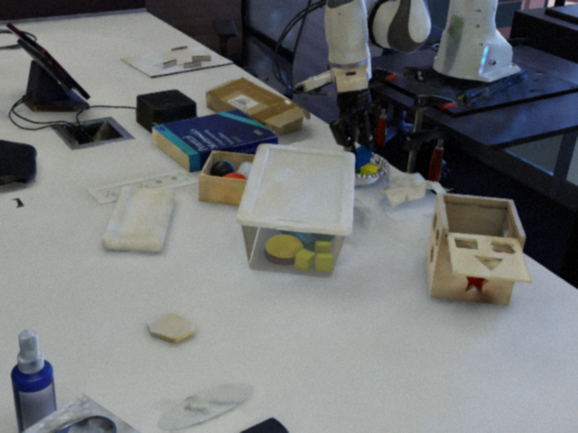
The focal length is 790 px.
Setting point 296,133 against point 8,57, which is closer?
point 296,133

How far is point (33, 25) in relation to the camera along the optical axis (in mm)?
2719

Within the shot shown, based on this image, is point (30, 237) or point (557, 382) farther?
point (30, 237)

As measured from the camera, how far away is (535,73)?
2.093m

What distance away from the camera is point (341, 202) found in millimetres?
1457

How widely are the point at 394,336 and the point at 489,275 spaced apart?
7.41 inches

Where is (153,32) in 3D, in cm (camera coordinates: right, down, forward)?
(-47.3, -64.3, 274.9)

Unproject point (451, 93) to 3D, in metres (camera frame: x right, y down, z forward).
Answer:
(0.392, -0.298, 1.909)

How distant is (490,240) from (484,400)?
291 millimetres

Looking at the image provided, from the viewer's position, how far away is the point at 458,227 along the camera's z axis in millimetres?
1488

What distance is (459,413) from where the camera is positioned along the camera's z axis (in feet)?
3.793

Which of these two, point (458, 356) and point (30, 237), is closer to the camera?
point (458, 356)

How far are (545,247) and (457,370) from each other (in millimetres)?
2027

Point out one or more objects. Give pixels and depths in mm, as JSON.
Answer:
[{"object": "blue block", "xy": [368, 154], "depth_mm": 1755}, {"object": "plastic bin", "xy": [261, 253], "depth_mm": 1427}, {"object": "wooden shape sorter cube", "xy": [494, 219], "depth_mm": 1474}, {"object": "white bin lid", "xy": [316, 174], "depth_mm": 1564}, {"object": "brown cardboard box", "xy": [282, 115], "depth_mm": 1991}]

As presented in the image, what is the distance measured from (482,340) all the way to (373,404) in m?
0.261

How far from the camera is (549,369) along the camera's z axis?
4.135ft

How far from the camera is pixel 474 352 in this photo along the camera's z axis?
4.220 feet

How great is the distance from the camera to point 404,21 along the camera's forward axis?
1.570 metres
